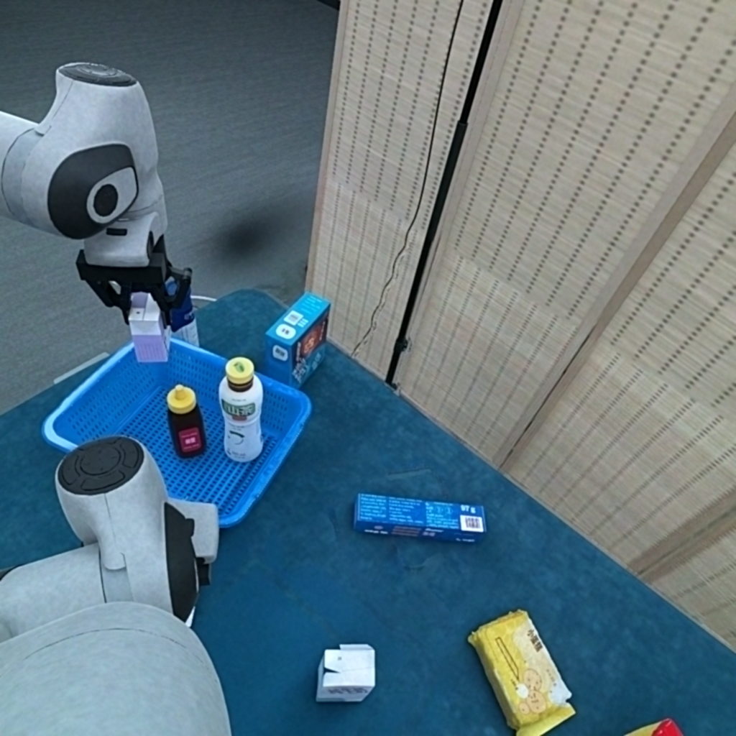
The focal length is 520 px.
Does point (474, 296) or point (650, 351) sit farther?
point (474, 296)

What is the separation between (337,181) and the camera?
63.32 inches

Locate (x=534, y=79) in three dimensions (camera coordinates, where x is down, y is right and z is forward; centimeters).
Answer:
(-60.1, 34.7, 107.6)

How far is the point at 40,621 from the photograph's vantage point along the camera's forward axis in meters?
0.390

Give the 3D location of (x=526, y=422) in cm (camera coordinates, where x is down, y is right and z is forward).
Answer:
(16.4, 47.8, 155.7)

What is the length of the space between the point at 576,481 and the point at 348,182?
1.120 metres

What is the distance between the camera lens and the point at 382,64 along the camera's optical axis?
1.302m

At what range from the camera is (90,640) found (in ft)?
0.692

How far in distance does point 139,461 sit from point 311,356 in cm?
58.1

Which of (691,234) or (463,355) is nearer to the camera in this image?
(691,234)

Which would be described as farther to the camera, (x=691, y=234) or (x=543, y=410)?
(x=543, y=410)

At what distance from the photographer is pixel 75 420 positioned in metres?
0.830

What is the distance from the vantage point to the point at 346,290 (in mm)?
1848

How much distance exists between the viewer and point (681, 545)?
1309mm

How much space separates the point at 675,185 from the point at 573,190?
0.202m

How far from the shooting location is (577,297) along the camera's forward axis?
124.3 cm

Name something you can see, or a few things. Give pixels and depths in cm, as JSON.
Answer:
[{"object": "long blue box", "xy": [440, 522], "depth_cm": 84.9}, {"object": "brown sauce bottle", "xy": [182, 438], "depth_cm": 83.8}, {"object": "blue basket", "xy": [60, 438], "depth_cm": 77.5}, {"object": "yellow snack pack", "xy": [534, 709], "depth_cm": 68.8}]

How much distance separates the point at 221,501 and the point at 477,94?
1.027 meters
